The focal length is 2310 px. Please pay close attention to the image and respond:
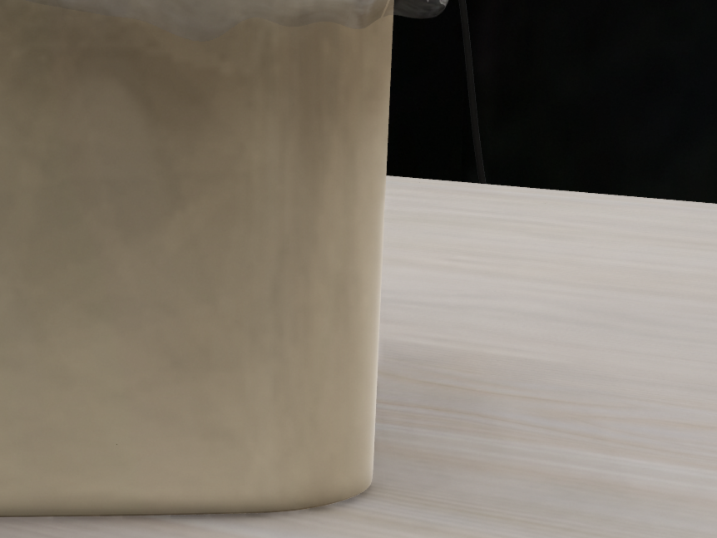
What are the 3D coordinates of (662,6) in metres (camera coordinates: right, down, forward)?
(0.270, -0.233, 2.049)

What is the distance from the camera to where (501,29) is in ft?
7.028

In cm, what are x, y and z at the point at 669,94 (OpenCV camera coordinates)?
(27.7, -15.6, 205.8)

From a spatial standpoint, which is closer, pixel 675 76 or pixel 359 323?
pixel 359 323

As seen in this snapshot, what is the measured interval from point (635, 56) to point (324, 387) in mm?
1607

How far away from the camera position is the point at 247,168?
48.3 centimetres

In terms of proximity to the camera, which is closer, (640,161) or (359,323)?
(359,323)

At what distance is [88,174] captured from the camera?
0.482 metres

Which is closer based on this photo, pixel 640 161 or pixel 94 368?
pixel 94 368

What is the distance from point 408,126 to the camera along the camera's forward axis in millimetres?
2179

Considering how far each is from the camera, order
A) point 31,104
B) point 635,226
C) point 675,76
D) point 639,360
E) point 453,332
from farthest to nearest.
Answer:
point 675,76, point 635,226, point 453,332, point 639,360, point 31,104

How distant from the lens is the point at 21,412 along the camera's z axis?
493 millimetres

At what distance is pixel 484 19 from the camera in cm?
215.1

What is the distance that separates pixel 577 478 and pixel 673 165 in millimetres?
1563

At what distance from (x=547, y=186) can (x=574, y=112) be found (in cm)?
7.5

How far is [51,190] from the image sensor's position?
48.2 cm

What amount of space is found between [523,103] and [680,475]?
1.626 m

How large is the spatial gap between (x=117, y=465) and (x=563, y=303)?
0.274 metres

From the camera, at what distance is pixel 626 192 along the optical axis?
2095 mm

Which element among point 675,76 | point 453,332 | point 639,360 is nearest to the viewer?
point 639,360

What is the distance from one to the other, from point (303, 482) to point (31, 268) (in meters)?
0.075

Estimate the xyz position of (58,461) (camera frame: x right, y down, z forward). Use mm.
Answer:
(-64, 41, 495)

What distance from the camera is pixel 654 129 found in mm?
2071
